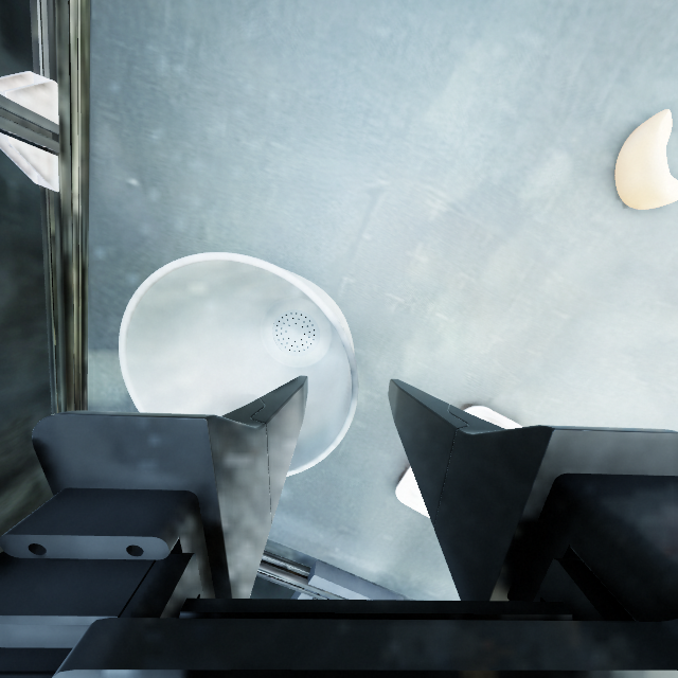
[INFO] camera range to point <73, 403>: 9.8 inches
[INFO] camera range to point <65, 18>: 5.9 inches
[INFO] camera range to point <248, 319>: 7.7 inches
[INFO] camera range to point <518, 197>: 6.5 inches
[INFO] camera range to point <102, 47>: 6.5 inches
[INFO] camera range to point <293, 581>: 11.5 inches
